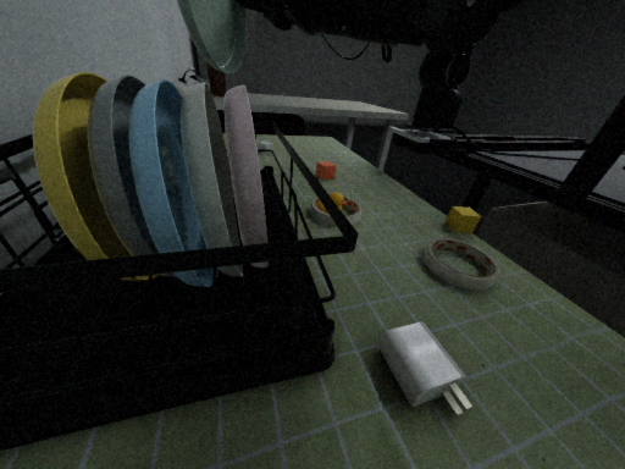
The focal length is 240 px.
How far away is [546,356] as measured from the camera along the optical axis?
0.759ft

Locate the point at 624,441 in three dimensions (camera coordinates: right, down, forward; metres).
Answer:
(0.235, 0.156, 0.178)

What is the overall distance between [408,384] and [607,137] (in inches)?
18.67

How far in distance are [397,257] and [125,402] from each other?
321mm

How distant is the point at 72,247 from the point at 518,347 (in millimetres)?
508

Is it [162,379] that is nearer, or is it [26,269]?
[26,269]

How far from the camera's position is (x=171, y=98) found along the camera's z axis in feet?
0.721

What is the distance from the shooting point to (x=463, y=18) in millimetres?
196

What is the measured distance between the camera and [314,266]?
310 millimetres

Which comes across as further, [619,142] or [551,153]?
[551,153]

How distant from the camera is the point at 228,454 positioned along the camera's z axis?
15.2 centimetres

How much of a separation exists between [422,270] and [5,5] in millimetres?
620

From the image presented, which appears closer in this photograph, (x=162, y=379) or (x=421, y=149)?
(x=162, y=379)

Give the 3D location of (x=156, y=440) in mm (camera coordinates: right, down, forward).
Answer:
(-103, 136, 155)

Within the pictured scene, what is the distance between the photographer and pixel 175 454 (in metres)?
0.150

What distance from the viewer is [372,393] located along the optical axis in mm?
189

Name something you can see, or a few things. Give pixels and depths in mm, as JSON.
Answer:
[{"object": "white tape roll", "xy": [476, 254], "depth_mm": 346}, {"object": "yellow cube", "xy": [459, 219], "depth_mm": 404}, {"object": "pink plate", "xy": [248, 171], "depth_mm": 170}, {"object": "black dish rack", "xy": [33, 277], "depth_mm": 105}]

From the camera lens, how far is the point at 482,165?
603 millimetres
